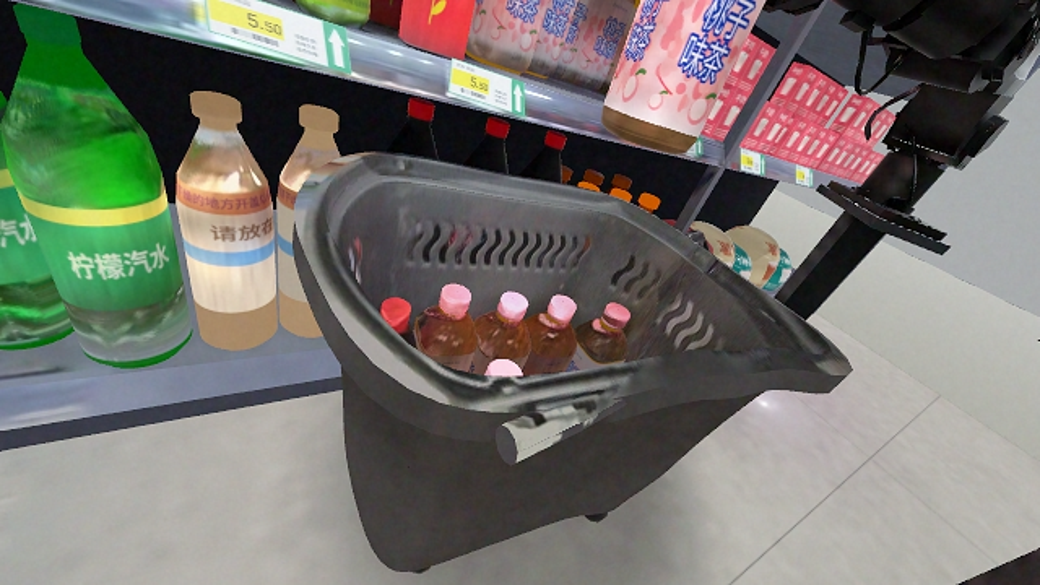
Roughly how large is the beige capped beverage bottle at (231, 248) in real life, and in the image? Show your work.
Physical size ≈ 29.2 cm
Edges: (203, 91), (250, 347)
Apparent size = sqrt((250 - 203)^2 + (347 - 91)^2) = 260 px
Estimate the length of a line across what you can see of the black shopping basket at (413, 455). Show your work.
Physical size ≈ 45.2 cm
Edges: (529, 177), (623, 503)
Apparent size = sqrt((623 - 529)^2 + (503 - 177)^2) = 339 px
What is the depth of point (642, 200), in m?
0.73
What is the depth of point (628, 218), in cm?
60.8
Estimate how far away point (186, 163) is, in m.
0.38
